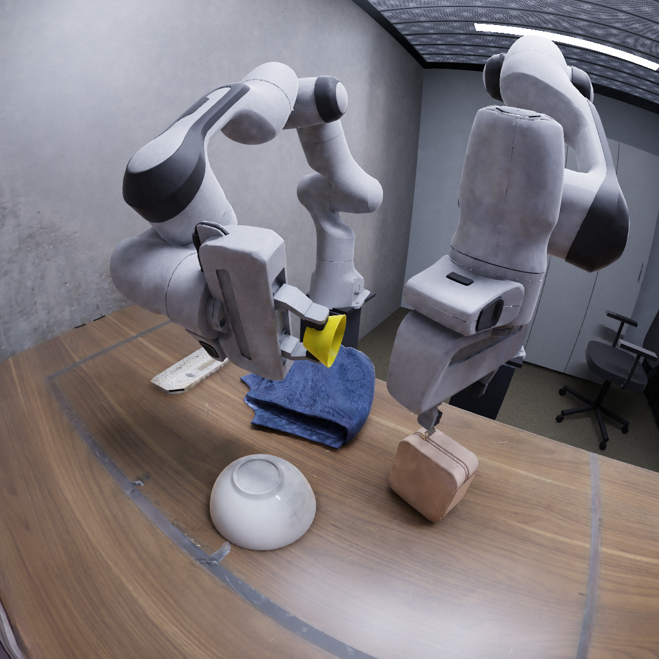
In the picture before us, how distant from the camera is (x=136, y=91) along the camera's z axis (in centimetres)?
68.8

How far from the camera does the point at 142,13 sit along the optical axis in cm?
55.3

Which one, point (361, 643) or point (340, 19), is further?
point (340, 19)

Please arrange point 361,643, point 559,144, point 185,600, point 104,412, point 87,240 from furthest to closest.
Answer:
point 87,240 > point 104,412 > point 185,600 > point 361,643 > point 559,144

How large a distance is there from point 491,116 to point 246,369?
1.203 ft

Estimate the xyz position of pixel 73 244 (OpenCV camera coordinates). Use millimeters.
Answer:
(-721, -239, 714)

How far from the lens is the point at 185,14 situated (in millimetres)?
661

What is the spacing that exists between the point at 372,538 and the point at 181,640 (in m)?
0.255

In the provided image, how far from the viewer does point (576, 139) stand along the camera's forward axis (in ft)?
0.912

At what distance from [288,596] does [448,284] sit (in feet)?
1.144

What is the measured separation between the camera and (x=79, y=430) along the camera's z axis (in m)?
0.445

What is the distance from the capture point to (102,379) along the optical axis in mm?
584

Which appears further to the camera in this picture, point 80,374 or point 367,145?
point 367,145

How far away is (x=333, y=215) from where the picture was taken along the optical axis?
0.907 meters

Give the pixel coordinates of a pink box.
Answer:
(421, 472)

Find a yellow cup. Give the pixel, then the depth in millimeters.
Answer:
(321, 345), 298 millimeters

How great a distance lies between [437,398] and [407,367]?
0.134ft

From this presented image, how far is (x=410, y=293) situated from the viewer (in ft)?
0.787

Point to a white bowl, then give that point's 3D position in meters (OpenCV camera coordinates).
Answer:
[257,484], at (-0.083, 0.178, 0.345)

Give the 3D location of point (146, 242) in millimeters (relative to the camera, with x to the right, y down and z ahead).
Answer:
(-220, -104, 345)
